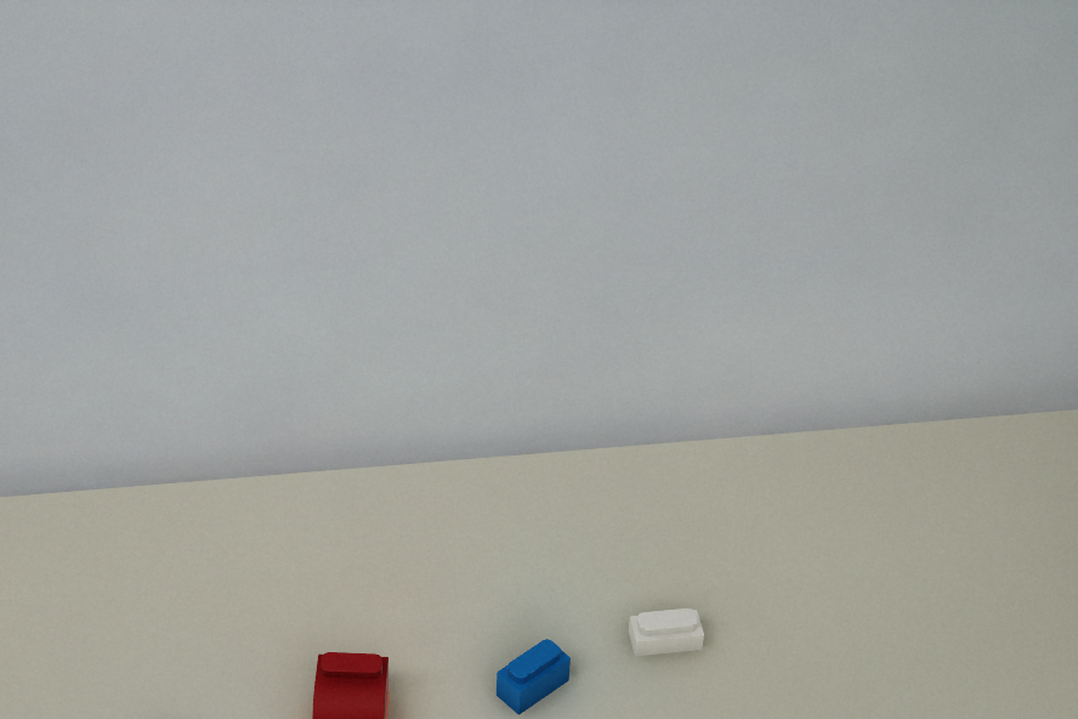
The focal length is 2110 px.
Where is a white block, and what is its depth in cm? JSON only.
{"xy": [663, 633], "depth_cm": 95.8}
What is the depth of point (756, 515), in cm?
102.9
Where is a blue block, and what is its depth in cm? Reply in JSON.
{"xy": [518, 674], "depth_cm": 92.7}
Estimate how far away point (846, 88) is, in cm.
93.5
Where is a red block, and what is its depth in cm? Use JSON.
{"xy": [349, 679], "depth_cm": 91.2}
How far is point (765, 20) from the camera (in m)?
0.905
